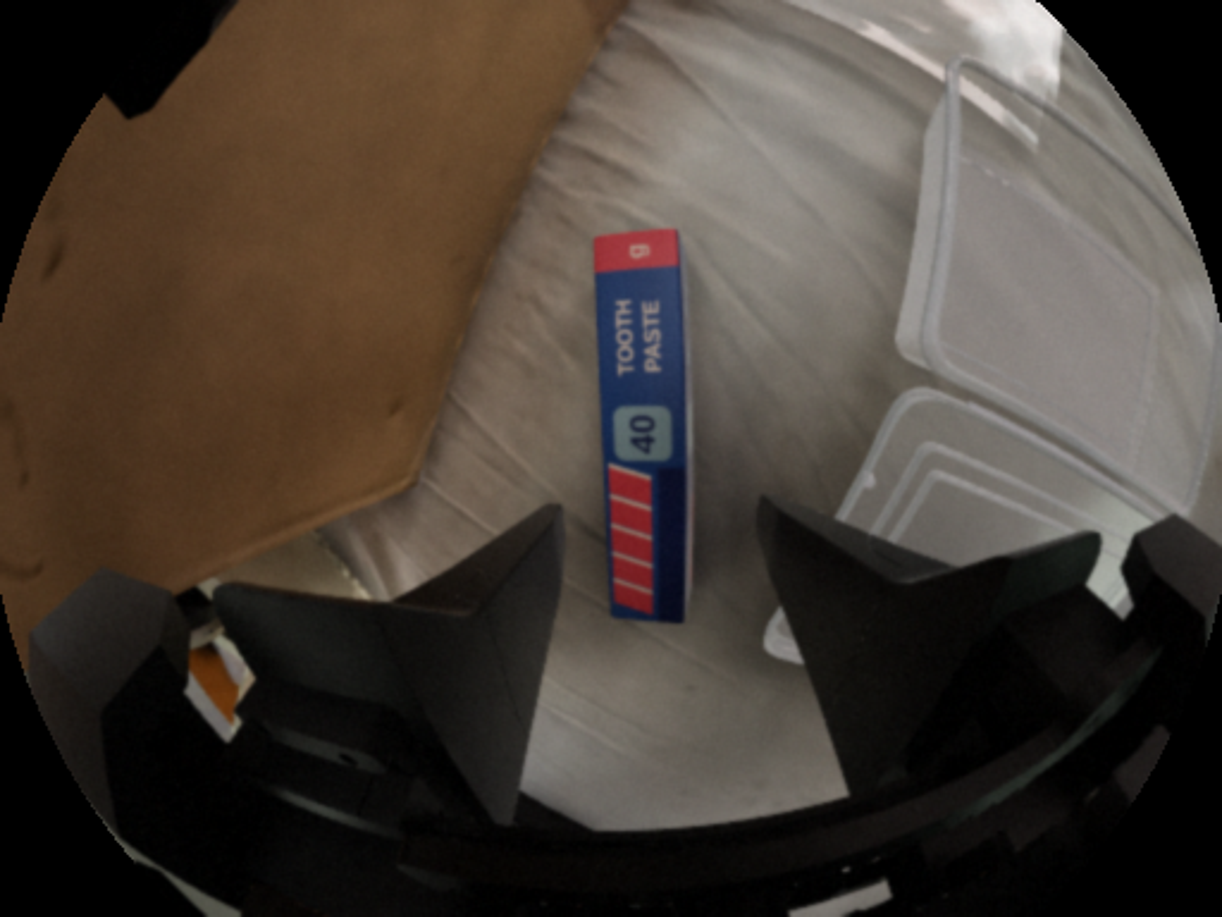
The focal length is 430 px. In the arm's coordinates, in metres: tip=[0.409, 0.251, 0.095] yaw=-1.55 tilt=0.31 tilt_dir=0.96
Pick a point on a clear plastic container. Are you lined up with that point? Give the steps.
Clear plastic container: pixel (1053, 330)
Spot straight below the gripper: (669, 504)
Gap right in the image ~ 0.145 m
Gap up in the image ~ 0.057 m
Image right, in the arm's axes = (cos(yaw), sin(yaw)) = (cos(-1.55), sin(-1.55)) = (0.021, -1.000)
Image up, in the arm's axes = (-sin(yaw), cos(yaw)) = (1.000, 0.021)
Move = gap right * image right + gap up * image up = 0.145 * (0.021, -1.000) + 0.057 * (1.000, 0.021) = (0.060, -0.144) m
Goal = tip + move = (0.409, 0.251) + (0.060, -0.144) = (0.469, 0.107) m
Distance to move = sqrt(0.060**2 + (-0.144)**2) = 0.156 m
Lined up (within 0.02 m)? 0.156 >= 0.02, so no
